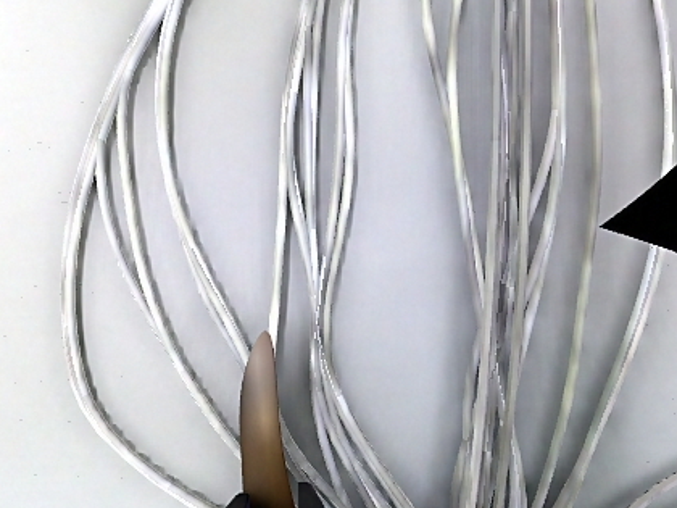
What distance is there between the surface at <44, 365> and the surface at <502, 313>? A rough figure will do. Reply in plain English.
The distance separating the surface at <44, 365> and the surface at <502, 313> is roughly 13 cm.
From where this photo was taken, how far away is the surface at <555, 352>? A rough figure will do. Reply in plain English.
Relative to the camera, the surface at <555, 352> sits at a depth of 13 cm.
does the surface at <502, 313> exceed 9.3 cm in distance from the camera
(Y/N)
Y
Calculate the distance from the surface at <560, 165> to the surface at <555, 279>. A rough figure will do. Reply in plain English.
The vector from the surface at <560, 165> to the surface at <555, 279> has a length of 3 cm.
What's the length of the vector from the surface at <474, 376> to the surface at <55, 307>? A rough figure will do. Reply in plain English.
The estimated distance from the surface at <55, 307> to the surface at <474, 376> is 11 cm.
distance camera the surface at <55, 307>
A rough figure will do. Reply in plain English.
The distance from the camera to the surface at <55, 307> is 12 cm.
